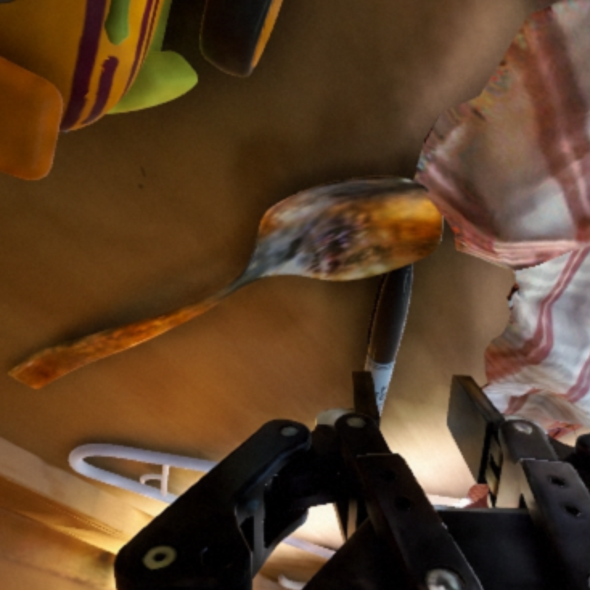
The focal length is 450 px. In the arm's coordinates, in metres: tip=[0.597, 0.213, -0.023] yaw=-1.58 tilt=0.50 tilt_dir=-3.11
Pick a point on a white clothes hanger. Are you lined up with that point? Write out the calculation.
White clothes hanger: pixel (177, 460)
Spot straight below the gripper: (398, 332)
Offset right in the picture ≈ -0.116 m
Offset up in the picture ≈ -0.106 m
Picture right, in the arm's axes = (cos(yaw), sin(yaw)) = (cos(-1.58), sin(-1.58)) = (-0.009, -1.000)
Picture up, in the arm's axes = (-sin(yaw), cos(yaw)) = (1.000, -0.009)
Move = offset right × picture right + offset up × picture up = -0.116 × (-0.009, -1.000) + (-0.106) × (1.000, -0.009) = (-0.105, 0.117) m
Target = tip + move = (0.597, 0.213) + (-0.105, 0.117) = (0.492, 0.330) m
Length of the move = √((-0.105)² + 0.117²) = 0.157 m
Lined up (within 0.02 m)? 0.157 ≥ 0.02, so no
